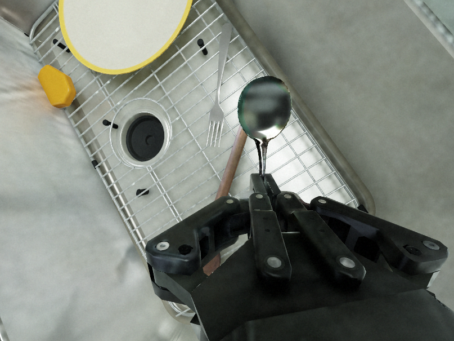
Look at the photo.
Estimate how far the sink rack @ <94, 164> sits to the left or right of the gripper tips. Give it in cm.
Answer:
left: 27.3 centimetres
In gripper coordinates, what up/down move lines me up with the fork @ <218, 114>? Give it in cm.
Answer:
up: 2.9 centimetres
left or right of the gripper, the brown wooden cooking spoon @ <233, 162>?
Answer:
left
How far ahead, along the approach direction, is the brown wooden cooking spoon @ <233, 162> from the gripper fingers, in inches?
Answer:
6.4 inches
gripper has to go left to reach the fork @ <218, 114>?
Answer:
yep
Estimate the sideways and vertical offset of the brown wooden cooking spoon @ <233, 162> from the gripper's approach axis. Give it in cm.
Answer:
left: 1.1 centimetres, down: 3.7 centimetres
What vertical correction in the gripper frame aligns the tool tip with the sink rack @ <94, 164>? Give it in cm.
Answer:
down: 6.6 centimetres
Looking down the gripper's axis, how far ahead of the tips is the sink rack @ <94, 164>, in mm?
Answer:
231 millimetres
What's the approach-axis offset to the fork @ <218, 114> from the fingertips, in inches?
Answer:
8.0 inches
